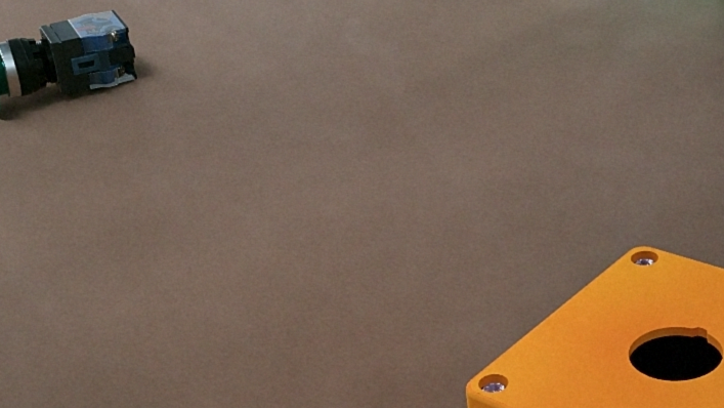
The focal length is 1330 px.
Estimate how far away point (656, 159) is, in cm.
53.7
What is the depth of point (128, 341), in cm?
48.8
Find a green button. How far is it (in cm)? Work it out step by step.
Position in the image: (65, 56)
Edge pixels: (46, 24), (61, 93)
Size in pixels = sqrt((61 - 46)^2 + (93 - 24)^2) = 71 px
True size ≈ 3.9 cm
Distance = focal length * true size / size in pixels = 1330 * 3.9 / 71 = 73.1 cm
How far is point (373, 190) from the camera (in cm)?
55.4
